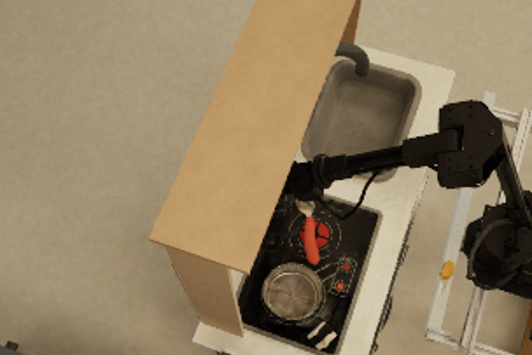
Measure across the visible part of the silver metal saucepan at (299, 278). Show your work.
Physical size ≈ 8.3 cm
Endpoints: (281, 265), (321, 294)
Size in pixels = √((321 - 281)² + (294 - 265)²) = 49 px
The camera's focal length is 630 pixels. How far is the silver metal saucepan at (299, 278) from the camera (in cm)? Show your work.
Distance = focal length · physical size / size in pixels = 630 · 8.3 / 49 = 106.7 cm
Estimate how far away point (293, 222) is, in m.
1.125
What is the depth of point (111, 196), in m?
1.923
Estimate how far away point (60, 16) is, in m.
2.172
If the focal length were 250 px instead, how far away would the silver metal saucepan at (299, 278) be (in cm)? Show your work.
Distance = focal length · physical size / size in pixels = 250 · 8.3 / 49 = 42.3 cm
